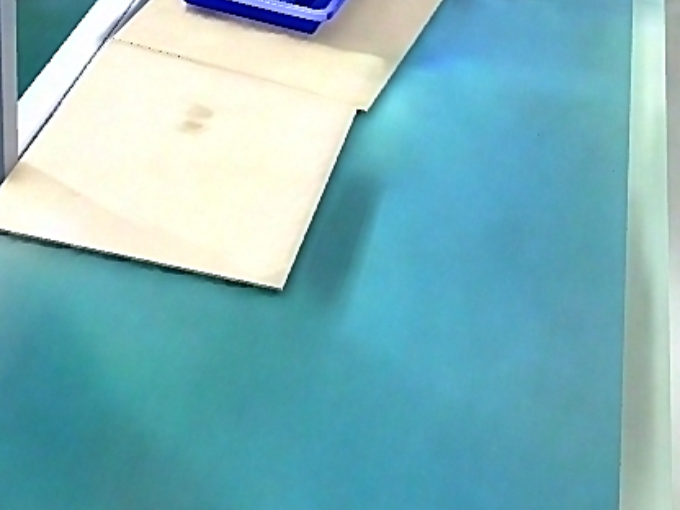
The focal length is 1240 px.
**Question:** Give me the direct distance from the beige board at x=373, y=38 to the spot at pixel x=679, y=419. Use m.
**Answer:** approx 1.00 metres

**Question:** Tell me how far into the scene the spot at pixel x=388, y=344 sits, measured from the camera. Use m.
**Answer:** 1.11 metres, roughly.

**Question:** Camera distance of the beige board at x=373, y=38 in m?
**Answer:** Around 1.55 metres.

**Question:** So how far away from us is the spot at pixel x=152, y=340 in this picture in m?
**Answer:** That's 1.07 metres.

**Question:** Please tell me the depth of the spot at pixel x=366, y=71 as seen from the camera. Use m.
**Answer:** Roughly 1.49 metres from the viewpoint.

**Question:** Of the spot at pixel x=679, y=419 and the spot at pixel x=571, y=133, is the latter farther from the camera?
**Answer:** No

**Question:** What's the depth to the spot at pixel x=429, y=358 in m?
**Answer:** Estimated at 1.10 metres.

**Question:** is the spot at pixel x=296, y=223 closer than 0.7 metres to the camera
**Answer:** No

